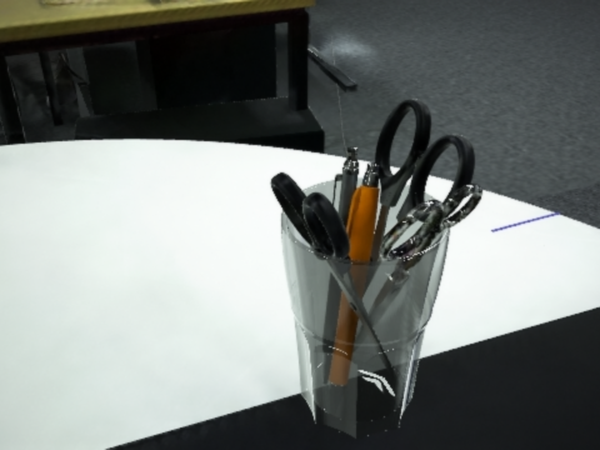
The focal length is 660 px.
Need depth of the pen at column 348, row 194 from the camera. Answer in a sentence. Seen from the camera, the pen at column 348, row 194 lies at a depth of 33.3 cm.
Of the point at column 15, row 280 and the glass at column 374, row 381, which one is farther from the camera? Answer in a sentence. Depth comparison of the glass at column 374, row 381 and the point at column 15, row 280: the farther is the point at column 15, row 280.
depth from camera for the point at column 269, row 243
Answer in a sentence. The image puts the point at column 269, row 243 at a depth of 50.5 cm.
Range to the mottled scissors at column 438, row 226? Answer in a sentence. The estimated depth of the mottled scissors at column 438, row 226 from the camera is 28.6 cm.
